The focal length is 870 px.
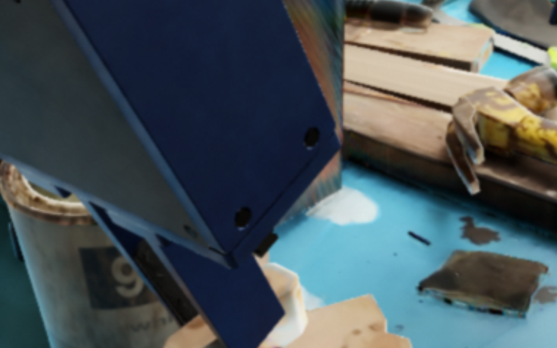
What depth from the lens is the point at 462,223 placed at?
1.855 feet

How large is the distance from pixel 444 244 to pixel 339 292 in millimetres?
79

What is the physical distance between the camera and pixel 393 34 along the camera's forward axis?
770 millimetres

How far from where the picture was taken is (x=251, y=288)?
0.304 m

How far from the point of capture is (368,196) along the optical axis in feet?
1.960

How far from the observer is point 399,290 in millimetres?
513

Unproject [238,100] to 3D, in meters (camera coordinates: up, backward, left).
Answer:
(0.016, -0.190, 0.009)

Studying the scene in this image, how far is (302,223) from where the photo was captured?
57.4 cm

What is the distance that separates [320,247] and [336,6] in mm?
146

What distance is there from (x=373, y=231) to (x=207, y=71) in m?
0.394

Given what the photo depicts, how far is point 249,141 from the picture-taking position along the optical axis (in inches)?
7.71

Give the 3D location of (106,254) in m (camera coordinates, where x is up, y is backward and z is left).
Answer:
(-0.036, -0.389, 0.078)

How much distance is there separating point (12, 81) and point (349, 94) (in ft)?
1.564

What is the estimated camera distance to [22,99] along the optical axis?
0.211 meters

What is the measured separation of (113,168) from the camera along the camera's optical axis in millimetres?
205

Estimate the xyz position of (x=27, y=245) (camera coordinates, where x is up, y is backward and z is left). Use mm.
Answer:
(-34, -406, 120)
